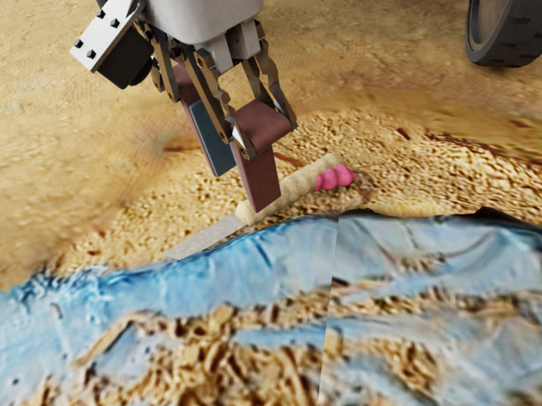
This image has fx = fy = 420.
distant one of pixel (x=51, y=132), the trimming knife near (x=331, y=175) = Pixel (x=51, y=132)
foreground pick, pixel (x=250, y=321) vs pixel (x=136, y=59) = Pixel (x=136, y=59)
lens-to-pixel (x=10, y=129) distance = 15.0 inches
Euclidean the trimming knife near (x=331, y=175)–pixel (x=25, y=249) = 8.9 inches
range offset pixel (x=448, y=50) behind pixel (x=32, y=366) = 9.3 inches
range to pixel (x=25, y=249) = 11.3 inches
